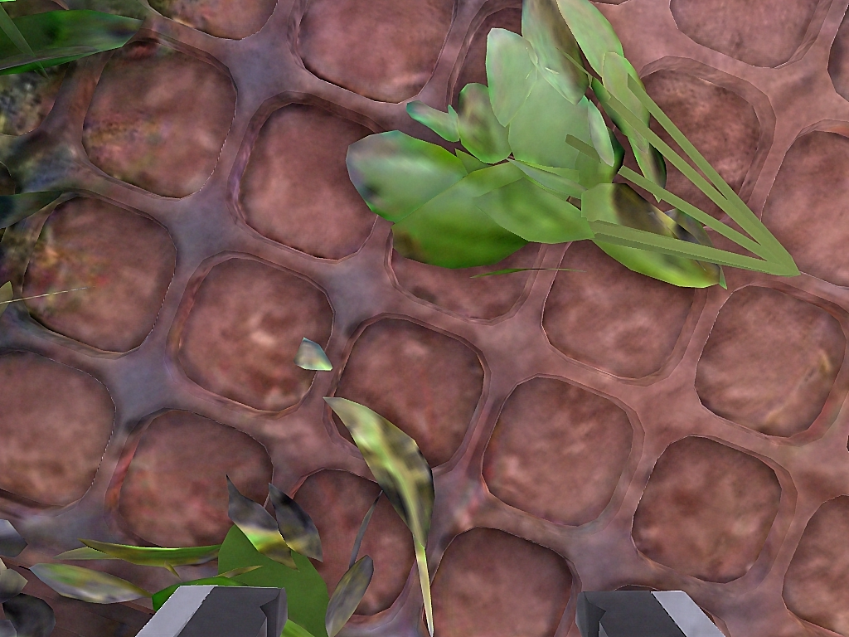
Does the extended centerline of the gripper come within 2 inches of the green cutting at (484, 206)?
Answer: no
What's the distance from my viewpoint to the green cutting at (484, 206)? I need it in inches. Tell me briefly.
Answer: Estimated at 5.2 inches.
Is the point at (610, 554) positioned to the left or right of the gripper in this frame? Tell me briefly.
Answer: Right for the point at (610, 554).
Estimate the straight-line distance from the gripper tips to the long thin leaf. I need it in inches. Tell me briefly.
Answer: approx 2.3 inches
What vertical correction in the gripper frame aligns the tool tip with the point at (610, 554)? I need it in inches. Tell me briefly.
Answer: Move the gripper 0.6 inches down.
